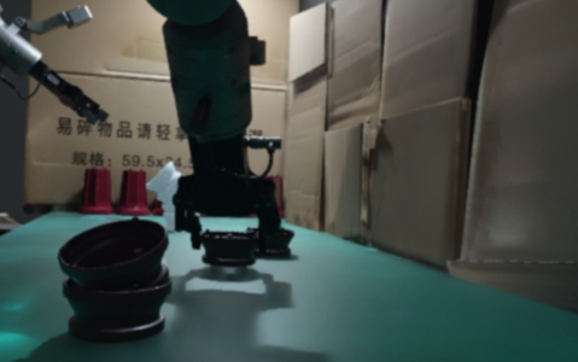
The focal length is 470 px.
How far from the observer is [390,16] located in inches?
26.16

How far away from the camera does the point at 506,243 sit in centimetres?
43.8

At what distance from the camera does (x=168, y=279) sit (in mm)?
269

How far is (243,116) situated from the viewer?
1.134ft

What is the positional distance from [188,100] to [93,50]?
0.84 meters

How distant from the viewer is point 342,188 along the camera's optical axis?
29.88 inches

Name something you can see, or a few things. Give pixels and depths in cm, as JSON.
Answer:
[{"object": "dark cup", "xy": [217, 244], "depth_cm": 43.6}, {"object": "cardboard boxes", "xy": [303, 176], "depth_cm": 92.7}, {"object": "flattened carton", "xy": [374, 100], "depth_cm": 69.3}, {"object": "red tapered housing", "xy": [95, 192], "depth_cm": 99.6}]

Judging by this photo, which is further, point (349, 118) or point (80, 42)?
point (80, 42)

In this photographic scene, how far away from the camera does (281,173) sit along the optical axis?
3.796 ft

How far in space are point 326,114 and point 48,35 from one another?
651 mm

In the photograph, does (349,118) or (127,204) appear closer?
(349,118)

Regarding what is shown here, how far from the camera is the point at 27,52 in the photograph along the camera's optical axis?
799 mm

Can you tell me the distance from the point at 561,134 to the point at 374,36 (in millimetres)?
356

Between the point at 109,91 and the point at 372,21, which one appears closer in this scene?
the point at 372,21

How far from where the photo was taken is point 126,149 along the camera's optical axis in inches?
41.90

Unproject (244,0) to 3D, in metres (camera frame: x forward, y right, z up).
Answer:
(1.132, -0.107, 0.428)

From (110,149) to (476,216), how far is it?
833 mm

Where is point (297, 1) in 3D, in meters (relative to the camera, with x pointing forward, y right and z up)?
(1.165, 0.019, 0.435)
